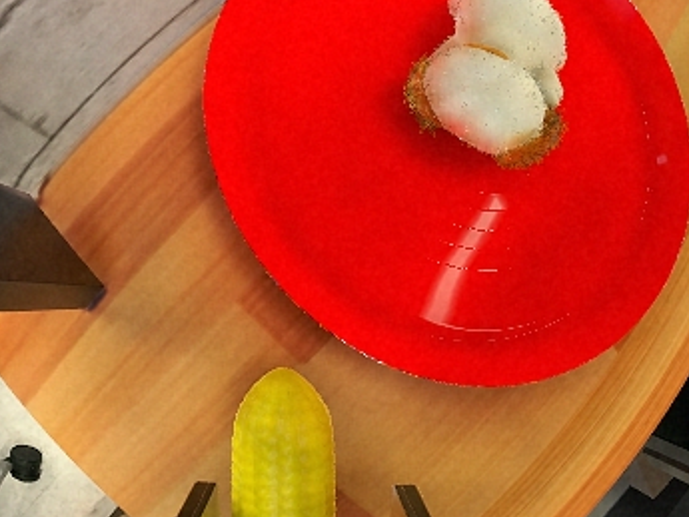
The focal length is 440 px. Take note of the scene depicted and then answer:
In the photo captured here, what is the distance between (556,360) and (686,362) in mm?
90

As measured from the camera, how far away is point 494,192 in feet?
0.47

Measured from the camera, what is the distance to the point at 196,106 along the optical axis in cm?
13.9

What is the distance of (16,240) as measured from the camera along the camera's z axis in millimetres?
97

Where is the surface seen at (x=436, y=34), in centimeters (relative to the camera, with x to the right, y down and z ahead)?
(3.4, -8.1, 14.5)

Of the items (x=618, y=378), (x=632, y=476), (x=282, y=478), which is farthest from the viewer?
(x=632, y=476)

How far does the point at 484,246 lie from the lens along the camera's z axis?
0.14 metres

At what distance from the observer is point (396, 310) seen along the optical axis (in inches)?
5.49

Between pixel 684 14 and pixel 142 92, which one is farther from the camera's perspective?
pixel 684 14

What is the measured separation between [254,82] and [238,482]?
0.12 metres

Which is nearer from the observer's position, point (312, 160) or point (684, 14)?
point (312, 160)

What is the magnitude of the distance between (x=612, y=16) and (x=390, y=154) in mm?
123

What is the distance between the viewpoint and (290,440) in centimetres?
10.8

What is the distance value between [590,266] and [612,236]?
0.054 ft

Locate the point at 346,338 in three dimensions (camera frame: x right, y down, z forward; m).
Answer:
(0.001, 0.022, 0.119)

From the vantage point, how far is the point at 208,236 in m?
0.14

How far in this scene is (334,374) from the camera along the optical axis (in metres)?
0.14
